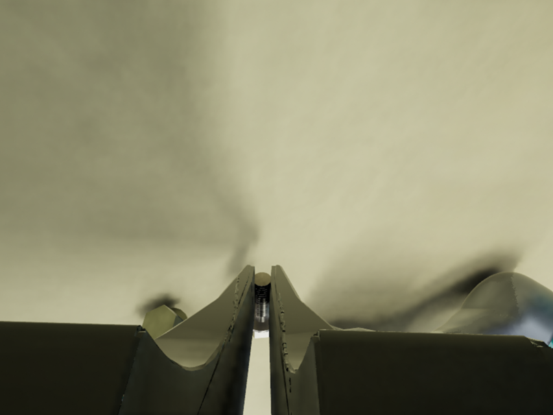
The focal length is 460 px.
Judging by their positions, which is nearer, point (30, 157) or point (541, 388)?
point (541, 388)

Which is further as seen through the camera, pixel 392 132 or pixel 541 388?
pixel 392 132

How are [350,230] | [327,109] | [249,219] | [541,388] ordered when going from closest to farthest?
[541,388]
[327,109]
[249,219]
[350,230]

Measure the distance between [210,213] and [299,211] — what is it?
0.03m

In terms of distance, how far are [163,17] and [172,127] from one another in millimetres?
28

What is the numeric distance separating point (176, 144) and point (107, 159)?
0.058 feet

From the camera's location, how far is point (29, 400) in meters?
0.03

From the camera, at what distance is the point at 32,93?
0.10 m

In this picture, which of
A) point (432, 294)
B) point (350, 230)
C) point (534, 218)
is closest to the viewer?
point (350, 230)

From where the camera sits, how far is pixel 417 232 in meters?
0.19

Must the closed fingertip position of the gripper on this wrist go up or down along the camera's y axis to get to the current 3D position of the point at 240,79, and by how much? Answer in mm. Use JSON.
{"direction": "up", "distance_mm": 48}

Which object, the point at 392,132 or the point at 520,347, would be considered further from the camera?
the point at 392,132

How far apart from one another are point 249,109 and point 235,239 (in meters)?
0.05

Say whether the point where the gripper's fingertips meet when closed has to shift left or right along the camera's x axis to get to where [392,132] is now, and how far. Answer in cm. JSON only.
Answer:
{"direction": "right", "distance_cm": 4.1}

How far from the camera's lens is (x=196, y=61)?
107mm

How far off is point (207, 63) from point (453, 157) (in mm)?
95

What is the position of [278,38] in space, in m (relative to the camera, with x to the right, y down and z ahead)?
(0.000, -0.040, 0.109)

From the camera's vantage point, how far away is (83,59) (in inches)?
3.90

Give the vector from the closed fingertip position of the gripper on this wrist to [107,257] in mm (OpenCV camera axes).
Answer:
(-48, -1, 0)

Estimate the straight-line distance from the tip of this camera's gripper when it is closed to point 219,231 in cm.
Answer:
1.8

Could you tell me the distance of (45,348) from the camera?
0.113 ft

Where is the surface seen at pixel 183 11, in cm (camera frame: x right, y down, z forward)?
(-2.0, -4.2, 9.8)

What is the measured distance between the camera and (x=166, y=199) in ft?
0.44

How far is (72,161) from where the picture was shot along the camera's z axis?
116 mm

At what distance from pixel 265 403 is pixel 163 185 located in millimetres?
188

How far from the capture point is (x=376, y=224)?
0.573 feet

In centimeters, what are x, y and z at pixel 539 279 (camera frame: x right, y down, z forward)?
(15.1, 4.1, 26.1)
